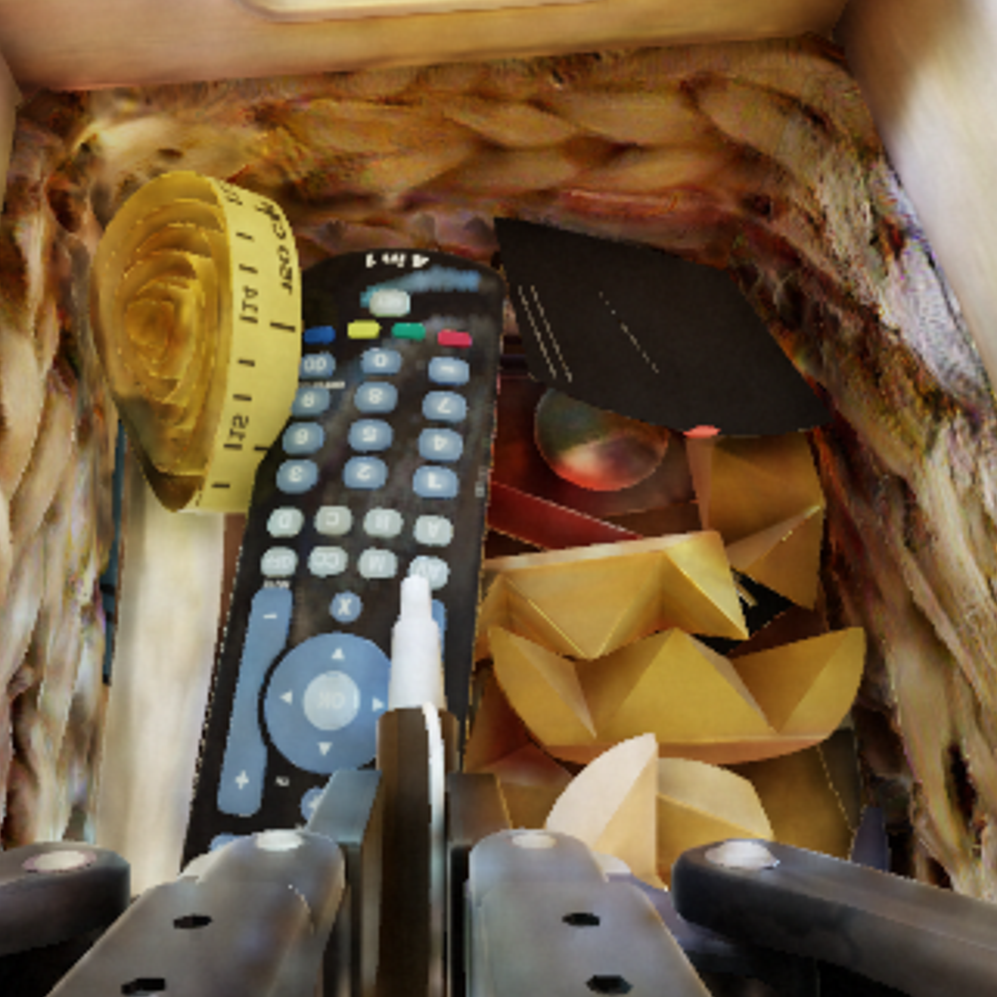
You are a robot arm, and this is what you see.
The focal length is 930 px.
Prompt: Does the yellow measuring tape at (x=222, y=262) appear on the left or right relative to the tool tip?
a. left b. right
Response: a.

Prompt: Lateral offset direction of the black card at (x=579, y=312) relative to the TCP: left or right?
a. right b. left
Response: a.

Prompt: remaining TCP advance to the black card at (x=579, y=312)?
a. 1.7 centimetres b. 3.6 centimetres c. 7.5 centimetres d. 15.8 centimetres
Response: c.

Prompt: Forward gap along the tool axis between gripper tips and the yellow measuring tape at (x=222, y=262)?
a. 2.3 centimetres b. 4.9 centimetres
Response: b.

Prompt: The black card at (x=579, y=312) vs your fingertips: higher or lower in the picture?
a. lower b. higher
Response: b.

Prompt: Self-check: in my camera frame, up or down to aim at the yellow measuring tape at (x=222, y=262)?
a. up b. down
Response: a.

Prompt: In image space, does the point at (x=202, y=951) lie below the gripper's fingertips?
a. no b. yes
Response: b.

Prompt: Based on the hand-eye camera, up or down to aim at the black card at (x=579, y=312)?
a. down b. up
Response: b.

